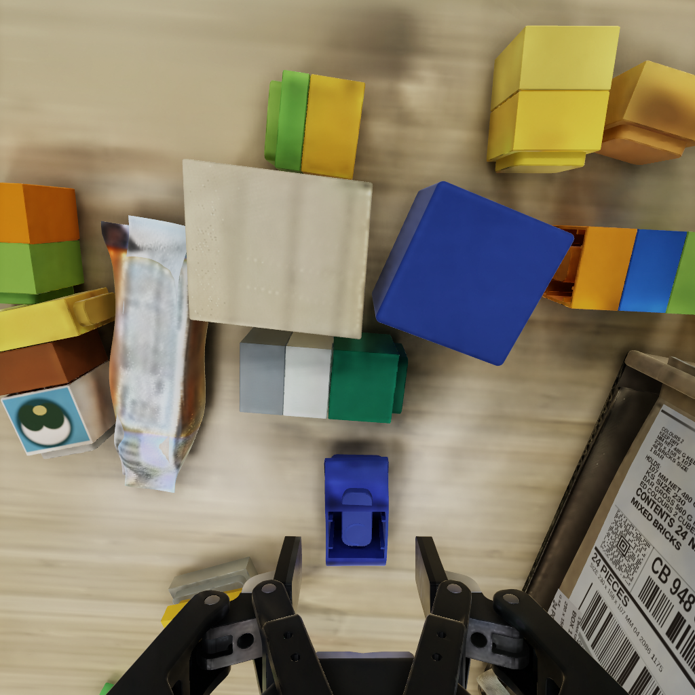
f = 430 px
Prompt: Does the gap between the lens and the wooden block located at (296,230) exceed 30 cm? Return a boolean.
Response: false

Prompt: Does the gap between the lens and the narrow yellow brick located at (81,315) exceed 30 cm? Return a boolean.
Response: false

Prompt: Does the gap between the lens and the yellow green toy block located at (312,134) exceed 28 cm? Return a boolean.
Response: false

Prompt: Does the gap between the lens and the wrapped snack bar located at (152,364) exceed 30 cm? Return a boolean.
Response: false

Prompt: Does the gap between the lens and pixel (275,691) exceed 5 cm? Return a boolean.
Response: true

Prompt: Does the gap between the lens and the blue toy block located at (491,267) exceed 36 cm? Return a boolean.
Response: false

